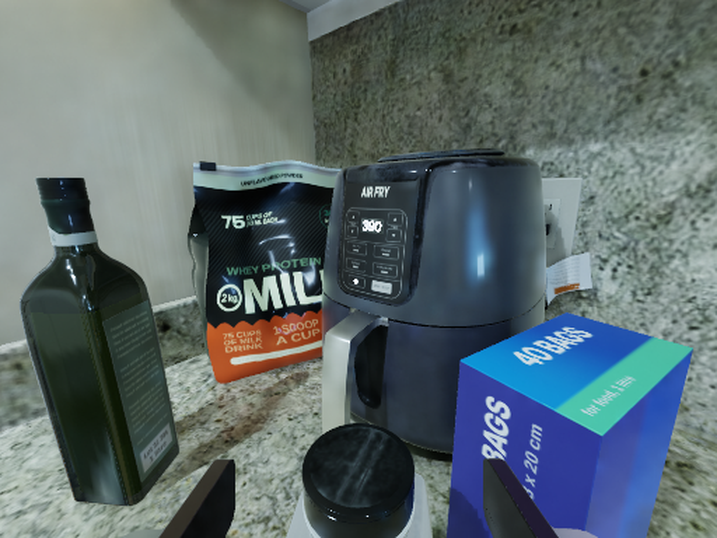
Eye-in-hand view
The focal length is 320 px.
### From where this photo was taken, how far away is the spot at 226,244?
47.3 cm.

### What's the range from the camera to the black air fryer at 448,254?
28.9 cm.

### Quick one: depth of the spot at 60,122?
42.2 cm.

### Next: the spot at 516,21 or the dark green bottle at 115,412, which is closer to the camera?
The dark green bottle at 115,412.

